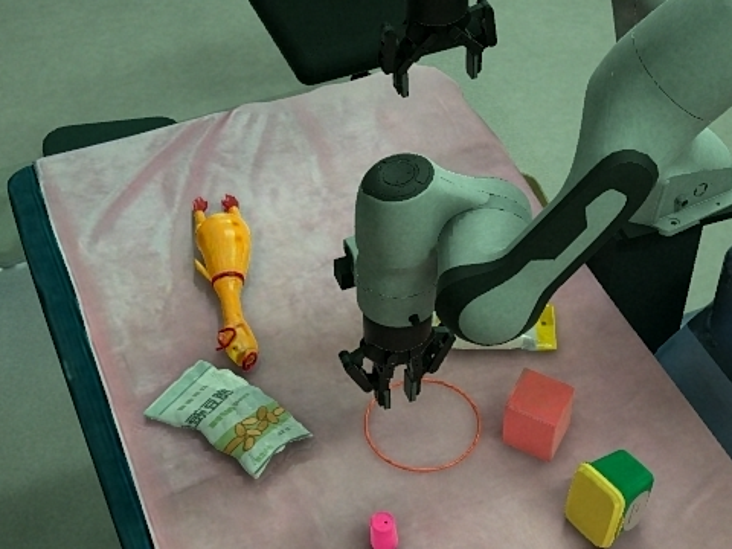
1. Estimate the distance between the camera and the green yellow box at (609,487). Reply in plain English.
Estimated at 4.9ft.
2. Determine the additional camera distance of the yellow rubber chicken at (226,252) over the small bright pink cylinder at (382,534). Reply in plain English.
The yellow rubber chicken at (226,252) is farther by 1.0ft.
3. How far from the camera would you say the reddish block at (539,432) is? Reply in plain English.
Around 5.3ft.
4. Looking at this photo, is the light green snack bag at (266,432) farther from the camera than the surface at (629,247)?
No.
